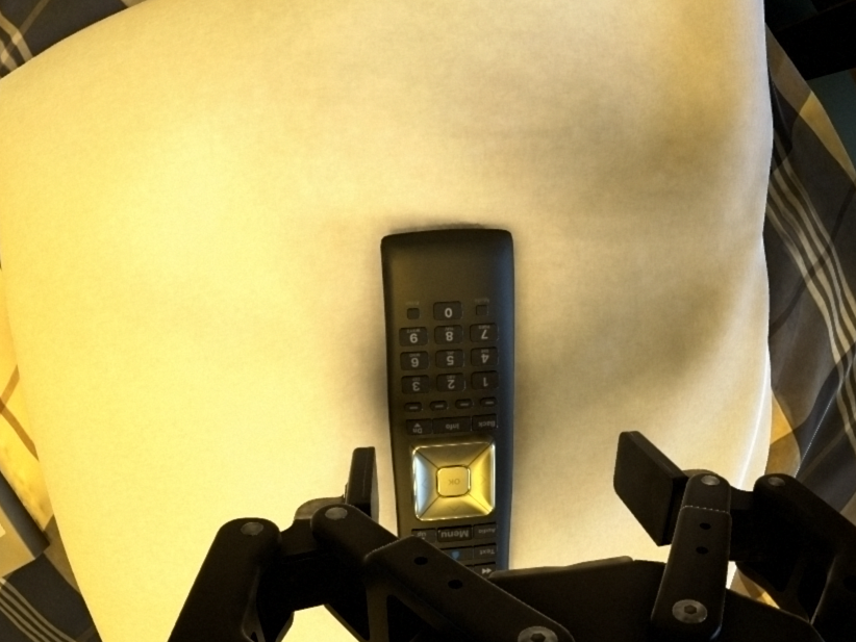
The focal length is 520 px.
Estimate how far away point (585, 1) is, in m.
0.192
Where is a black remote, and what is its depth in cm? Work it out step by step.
Location: (453, 465)
Endpoints: (388, 406), (514, 402)
Apparent size = sqrt((514 - 388)^2 + (406 - 402)^2) = 126 px
Actual size: about 4.9 cm
Depth = focal length * actual size / apparent size = 520 * 4.9 / 126 = 20.2 cm
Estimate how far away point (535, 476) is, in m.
0.219
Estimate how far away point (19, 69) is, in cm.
21.1
